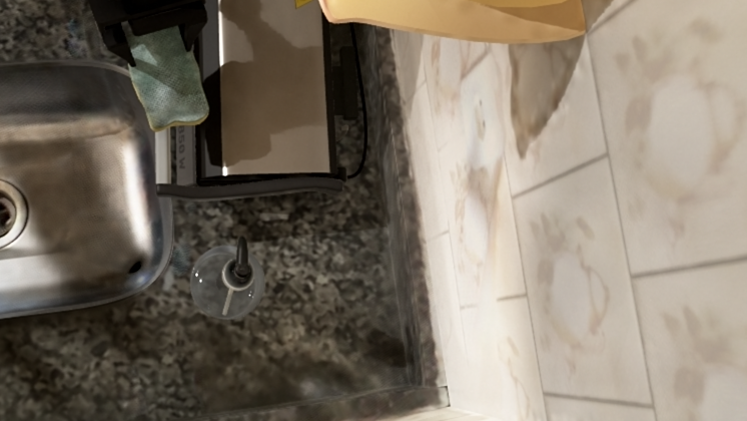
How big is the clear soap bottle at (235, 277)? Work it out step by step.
True size ≈ 7.4 cm
Opposite edges: (193, 299), (261, 265)
Apparent size = √((261 - 193)² + (299 - 265)²) = 76 px
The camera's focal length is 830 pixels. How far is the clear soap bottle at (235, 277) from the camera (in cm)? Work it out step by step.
Distance from the camera = focal length · true size / apparent size = 830 · 7.4 / 76 = 80.8 cm
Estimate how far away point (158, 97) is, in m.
0.836
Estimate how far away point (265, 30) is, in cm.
93.7
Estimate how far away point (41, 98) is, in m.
1.078
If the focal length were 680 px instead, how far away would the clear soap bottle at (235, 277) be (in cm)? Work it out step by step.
Distance from the camera = focal length · true size / apparent size = 680 · 7.4 / 76 = 66.2 cm
